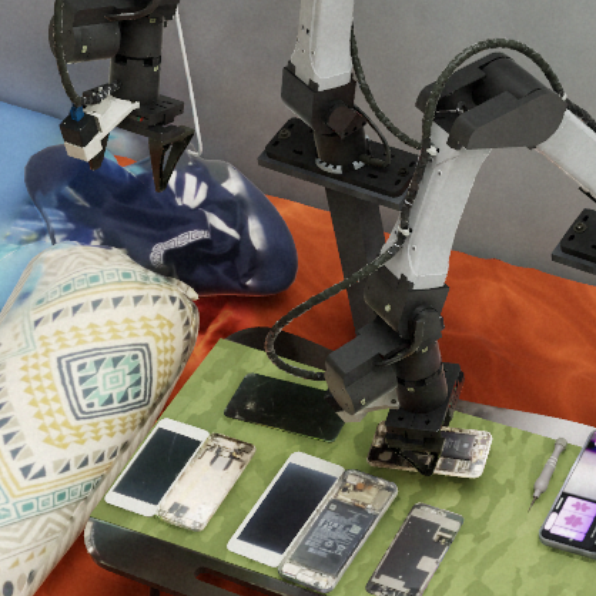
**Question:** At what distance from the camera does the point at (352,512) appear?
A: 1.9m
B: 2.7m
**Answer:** B

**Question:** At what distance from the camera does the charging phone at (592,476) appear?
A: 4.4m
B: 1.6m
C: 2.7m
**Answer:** C

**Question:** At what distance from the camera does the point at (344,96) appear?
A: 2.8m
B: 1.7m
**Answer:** A

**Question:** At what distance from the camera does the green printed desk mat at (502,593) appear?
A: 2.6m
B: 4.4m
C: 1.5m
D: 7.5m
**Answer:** A

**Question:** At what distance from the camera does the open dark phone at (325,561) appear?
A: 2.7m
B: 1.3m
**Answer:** A

